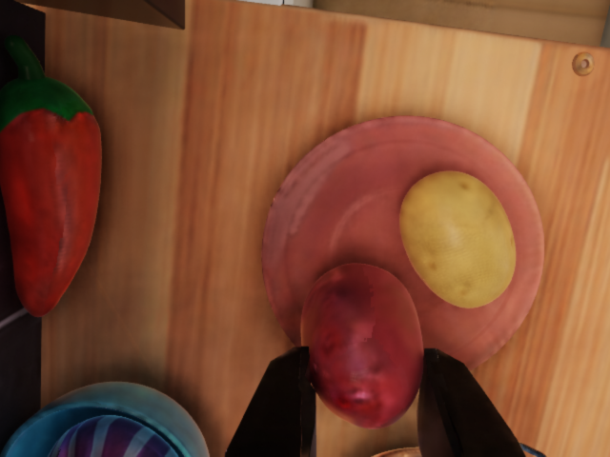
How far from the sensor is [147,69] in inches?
6.87

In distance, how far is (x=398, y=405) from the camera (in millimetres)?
121

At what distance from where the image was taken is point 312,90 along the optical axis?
0.569 feet

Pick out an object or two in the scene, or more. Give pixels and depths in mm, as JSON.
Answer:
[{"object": "yellow potato", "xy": [439, 231], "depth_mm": 147}, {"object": "dark red toy", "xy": [371, 374], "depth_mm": 118}, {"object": "red chili pepper", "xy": [66, 162], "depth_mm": 154}]

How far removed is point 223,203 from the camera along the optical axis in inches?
7.20

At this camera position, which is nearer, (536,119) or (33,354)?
(536,119)

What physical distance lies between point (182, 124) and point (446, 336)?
4.77 inches

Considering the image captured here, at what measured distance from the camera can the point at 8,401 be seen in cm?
17.9

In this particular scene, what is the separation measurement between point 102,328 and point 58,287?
3.0 centimetres

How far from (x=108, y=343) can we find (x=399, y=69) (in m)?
0.148

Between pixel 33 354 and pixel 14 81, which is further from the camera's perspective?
pixel 33 354

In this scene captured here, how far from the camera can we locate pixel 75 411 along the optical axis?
0.194 metres

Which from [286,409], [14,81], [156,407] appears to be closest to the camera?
[286,409]

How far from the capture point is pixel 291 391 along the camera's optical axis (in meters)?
0.120

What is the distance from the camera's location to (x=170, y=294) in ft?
0.626

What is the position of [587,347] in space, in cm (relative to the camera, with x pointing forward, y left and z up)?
(18.8, -10.8, -4.5)

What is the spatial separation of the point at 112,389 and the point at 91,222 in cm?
5.8

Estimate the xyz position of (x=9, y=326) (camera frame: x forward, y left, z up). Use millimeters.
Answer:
(174, 100, -33)
